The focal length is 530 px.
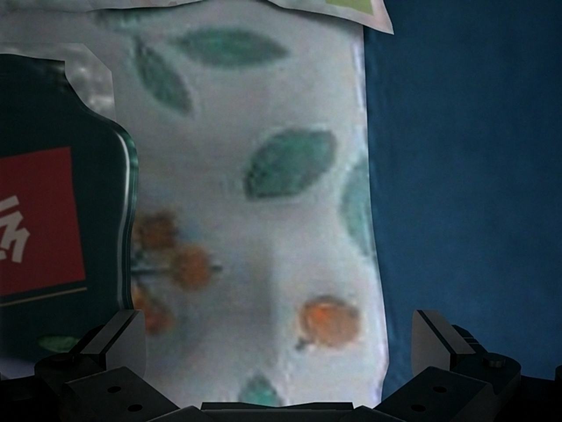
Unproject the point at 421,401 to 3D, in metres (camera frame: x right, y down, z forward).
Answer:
(0.025, 0.034, 0.096)

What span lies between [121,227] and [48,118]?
39mm

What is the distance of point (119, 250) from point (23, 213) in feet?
0.100

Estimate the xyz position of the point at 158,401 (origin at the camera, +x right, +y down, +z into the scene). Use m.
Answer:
(-0.022, 0.034, 0.095)

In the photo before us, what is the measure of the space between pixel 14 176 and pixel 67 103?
0.089 ft

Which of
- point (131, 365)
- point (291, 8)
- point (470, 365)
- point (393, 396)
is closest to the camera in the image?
point (393, 396)

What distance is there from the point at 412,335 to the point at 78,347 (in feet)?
0.329

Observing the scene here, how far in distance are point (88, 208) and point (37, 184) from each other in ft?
0.054

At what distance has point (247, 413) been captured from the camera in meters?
0.103

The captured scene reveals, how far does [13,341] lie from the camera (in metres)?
0.164

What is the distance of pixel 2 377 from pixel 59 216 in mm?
55

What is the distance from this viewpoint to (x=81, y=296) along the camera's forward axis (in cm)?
16.4

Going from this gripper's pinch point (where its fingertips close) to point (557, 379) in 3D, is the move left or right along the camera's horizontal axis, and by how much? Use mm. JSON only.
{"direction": "right", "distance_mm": 62}

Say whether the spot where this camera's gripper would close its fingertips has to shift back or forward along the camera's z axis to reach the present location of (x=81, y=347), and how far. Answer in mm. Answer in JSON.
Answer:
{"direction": "back", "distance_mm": 31}

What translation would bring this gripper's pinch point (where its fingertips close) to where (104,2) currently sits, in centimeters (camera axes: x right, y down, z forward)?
(-7.1, -12.5, 4.1)

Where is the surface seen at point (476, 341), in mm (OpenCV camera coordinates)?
(55, 37, 149)

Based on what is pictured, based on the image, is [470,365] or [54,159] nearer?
[470,365]

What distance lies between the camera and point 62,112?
0.518ft

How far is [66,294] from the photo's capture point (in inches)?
6.43

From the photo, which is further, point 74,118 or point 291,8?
point 291,8

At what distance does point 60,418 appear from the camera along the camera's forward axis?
0.353 feet

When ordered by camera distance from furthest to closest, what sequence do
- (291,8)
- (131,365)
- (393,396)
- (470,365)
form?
(291,8) > (131,365) > (470,365) > (393,396)

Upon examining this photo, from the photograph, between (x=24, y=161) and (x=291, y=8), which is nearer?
(x=24, y=161)

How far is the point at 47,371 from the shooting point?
0.389 ft

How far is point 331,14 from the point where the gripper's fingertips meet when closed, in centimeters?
12.5

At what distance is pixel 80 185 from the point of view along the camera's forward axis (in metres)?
0.160

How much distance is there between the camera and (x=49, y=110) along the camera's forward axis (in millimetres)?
157
